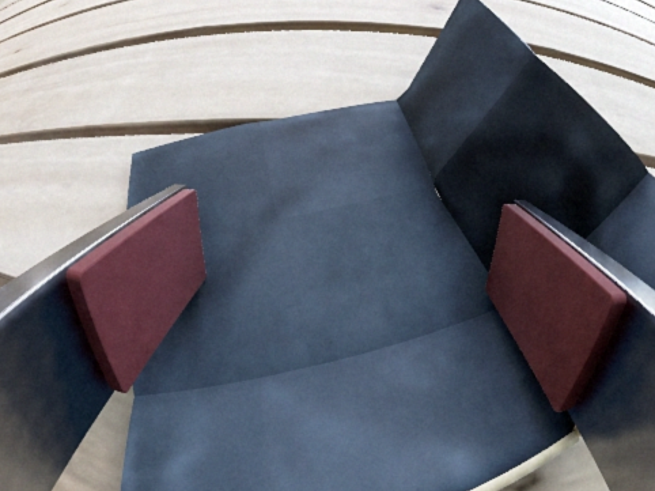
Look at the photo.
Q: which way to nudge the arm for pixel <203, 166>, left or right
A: left
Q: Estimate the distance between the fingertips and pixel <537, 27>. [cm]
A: 17.9
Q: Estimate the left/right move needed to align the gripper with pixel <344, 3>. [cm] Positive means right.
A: -0.3
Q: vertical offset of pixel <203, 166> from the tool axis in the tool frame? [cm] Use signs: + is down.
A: -1.3
